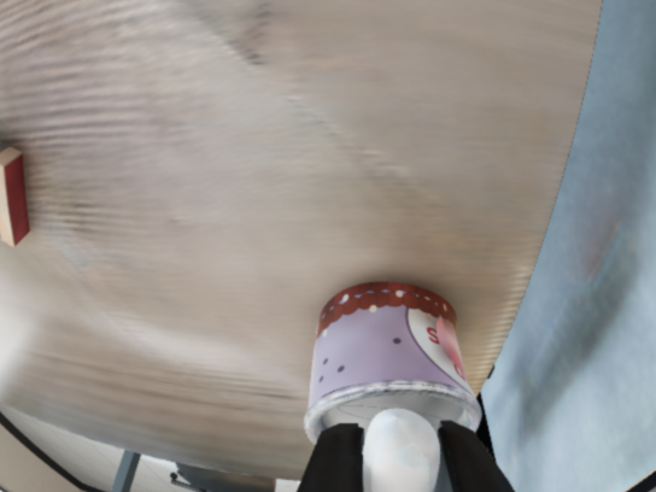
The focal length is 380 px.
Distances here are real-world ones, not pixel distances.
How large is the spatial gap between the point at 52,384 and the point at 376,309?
0.31 metres

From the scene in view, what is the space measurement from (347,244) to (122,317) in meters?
0.14

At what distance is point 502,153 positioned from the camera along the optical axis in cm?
12.0

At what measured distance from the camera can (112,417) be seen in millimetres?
279

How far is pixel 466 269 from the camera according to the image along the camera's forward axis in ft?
0.49

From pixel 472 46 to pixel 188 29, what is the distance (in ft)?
0.30

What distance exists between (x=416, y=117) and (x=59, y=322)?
0.24 m

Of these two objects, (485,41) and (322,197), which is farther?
(322,197)

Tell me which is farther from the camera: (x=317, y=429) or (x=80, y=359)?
(x=80, y=359)

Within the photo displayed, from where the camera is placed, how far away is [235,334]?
0.19m

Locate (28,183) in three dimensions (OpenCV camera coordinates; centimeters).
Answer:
(-14.7, -2.8, 14.3)

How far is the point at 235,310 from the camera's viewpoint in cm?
17.5

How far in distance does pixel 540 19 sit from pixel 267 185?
0.11m

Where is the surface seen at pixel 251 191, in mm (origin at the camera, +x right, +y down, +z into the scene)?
(-29, -20, 137)

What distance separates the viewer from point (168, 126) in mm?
124

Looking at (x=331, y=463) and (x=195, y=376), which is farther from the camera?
(x=195, y=376)

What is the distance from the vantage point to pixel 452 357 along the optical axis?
0.435 ft

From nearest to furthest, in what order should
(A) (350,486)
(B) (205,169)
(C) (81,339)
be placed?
(A) (350,486)
(B) (205,169)
(C) (81,339)

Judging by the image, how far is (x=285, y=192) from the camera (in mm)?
136

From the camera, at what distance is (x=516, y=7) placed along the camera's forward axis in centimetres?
9.0

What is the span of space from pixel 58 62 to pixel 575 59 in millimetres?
190

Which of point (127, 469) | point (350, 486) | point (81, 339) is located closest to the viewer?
point (350, 486)

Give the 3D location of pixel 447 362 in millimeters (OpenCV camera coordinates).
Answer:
(43, 43, 127)
